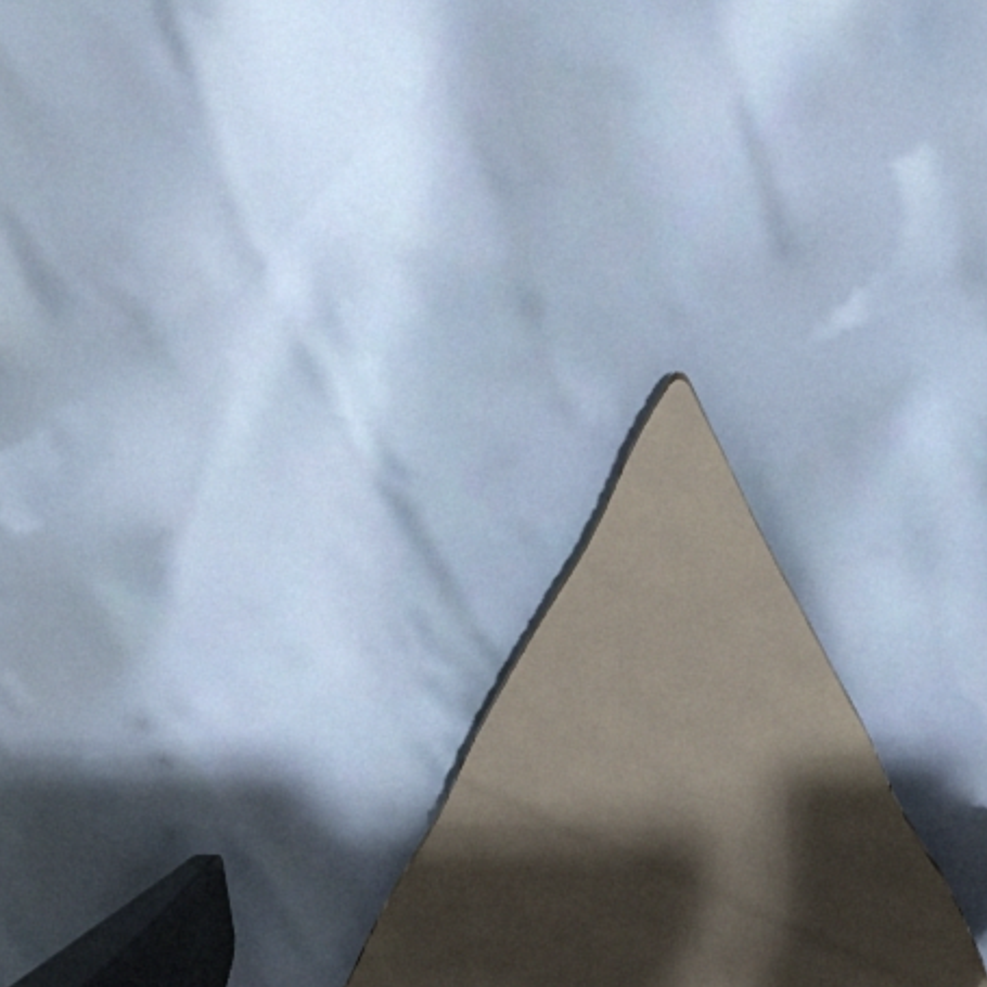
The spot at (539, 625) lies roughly 0.03 metres from the fingertips.
